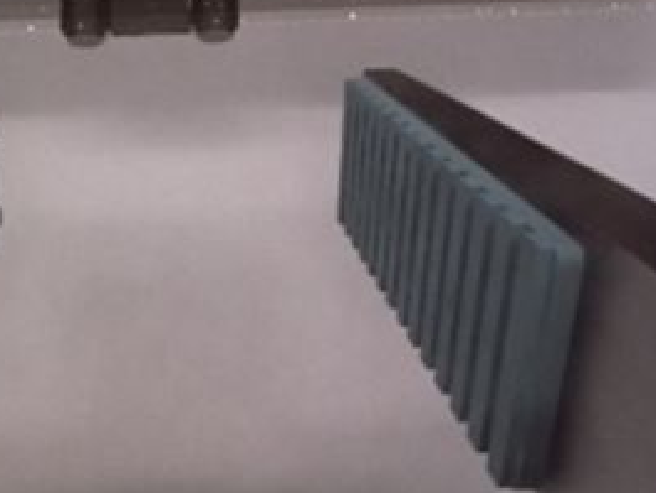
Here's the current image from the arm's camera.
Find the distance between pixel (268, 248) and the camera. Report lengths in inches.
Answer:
Maybe 6.2 in.
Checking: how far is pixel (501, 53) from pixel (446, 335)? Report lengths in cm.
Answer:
They're about 11.2 cm apart.
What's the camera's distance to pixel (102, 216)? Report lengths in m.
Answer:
Maybe 0.151 m.
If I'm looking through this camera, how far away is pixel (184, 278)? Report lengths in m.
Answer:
It's about 0.154 m away.
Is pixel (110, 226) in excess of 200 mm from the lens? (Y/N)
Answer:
N
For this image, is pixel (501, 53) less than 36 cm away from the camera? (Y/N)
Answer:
Y
